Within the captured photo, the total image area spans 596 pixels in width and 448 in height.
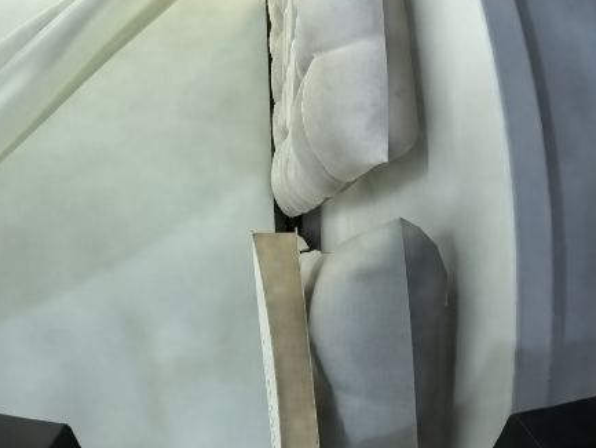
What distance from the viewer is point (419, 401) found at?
17.4cm

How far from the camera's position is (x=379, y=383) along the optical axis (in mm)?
181

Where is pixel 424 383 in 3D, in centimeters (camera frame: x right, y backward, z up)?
(5.7, -17.5, -7.1)

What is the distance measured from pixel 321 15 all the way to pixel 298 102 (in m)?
0.077

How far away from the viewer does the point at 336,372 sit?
199 millimetres

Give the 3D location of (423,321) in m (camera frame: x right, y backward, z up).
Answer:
(0.054, -0.175, -0.042)

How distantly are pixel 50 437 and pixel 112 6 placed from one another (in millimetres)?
405

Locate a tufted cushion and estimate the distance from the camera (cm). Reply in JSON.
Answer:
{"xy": [324, 99], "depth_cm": 22.6}

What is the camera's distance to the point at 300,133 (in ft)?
0.937

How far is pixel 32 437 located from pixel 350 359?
165 millimetres

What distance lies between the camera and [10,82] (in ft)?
1.016

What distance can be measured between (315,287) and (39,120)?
339mm

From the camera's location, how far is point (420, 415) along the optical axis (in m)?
0.174

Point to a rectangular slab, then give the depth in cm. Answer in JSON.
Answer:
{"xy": [293, 430], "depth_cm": 18.3}

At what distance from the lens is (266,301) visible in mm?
233

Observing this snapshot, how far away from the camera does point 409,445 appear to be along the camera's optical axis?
17.4 cm
